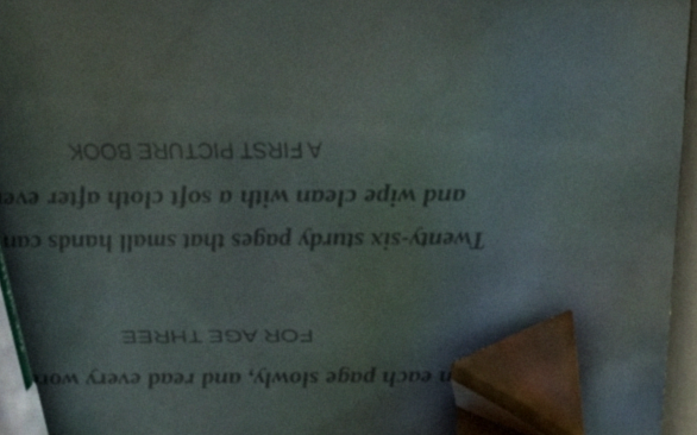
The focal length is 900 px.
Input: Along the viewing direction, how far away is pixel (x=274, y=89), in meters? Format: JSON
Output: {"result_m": 0.147}
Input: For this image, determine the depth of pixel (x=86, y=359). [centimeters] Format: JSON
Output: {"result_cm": 16.4}
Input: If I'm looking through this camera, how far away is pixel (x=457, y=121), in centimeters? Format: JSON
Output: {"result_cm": 14.4}
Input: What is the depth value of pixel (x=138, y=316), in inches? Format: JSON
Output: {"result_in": 6.3}
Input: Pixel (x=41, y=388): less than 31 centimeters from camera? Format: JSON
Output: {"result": true}
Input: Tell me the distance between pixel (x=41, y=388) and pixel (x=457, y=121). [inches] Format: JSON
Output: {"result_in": 3.5}
